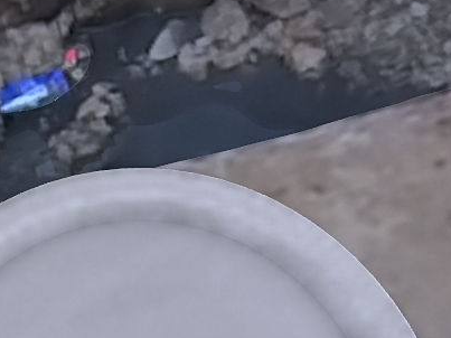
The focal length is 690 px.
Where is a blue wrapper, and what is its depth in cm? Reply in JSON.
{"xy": [66, 81], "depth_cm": 69.3}
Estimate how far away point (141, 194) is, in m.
0.109
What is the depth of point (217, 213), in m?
0.108
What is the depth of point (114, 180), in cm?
11.0
